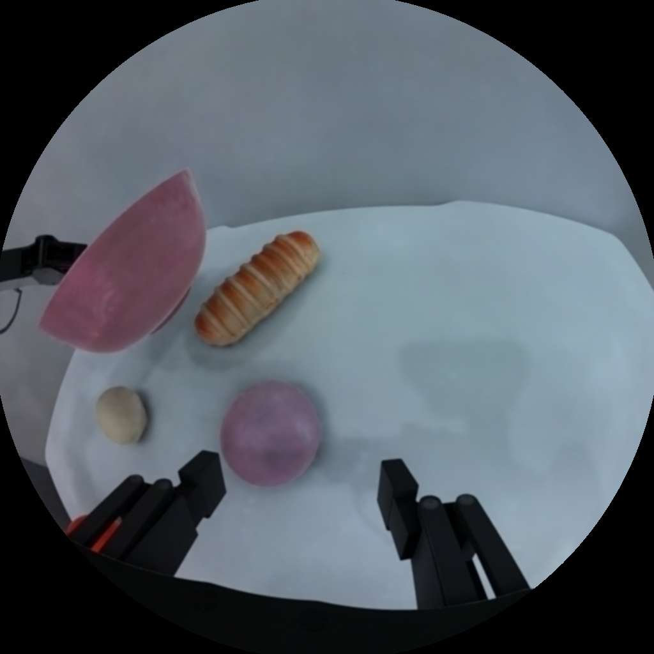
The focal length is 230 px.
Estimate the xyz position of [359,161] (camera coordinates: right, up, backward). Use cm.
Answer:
(4.3, 22.1, -25.0)

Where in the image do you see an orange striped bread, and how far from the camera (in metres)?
(251, 298), 0.182 metres

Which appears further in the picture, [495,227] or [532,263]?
[495,227]

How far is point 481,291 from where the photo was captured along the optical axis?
17.4 cm

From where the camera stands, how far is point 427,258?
0.209 m

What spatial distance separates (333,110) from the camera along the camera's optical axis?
0.193 metres

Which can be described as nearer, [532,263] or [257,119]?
[532,263]

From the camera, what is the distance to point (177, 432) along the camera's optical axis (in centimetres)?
16.3

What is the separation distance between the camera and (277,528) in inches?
4.31

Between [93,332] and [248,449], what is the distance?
0.101 m

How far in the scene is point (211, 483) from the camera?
5.7 centimetres

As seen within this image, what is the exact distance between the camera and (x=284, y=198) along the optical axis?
31.6cm

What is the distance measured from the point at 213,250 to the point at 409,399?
34.1cm

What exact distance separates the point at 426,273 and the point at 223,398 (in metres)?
0.214

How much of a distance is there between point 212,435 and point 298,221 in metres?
0.284

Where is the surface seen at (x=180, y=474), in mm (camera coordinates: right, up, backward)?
(-45, -45, -50)

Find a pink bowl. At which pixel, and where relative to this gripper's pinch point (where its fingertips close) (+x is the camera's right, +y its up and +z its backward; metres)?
(165,247), offset (-0.068, 0.093, -0.023)

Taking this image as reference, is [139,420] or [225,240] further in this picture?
[225,240]

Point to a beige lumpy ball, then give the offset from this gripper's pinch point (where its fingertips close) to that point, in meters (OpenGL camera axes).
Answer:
(122, 417), offset (-0.180, -0.029, -0.077)

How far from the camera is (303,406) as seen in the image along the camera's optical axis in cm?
12.7
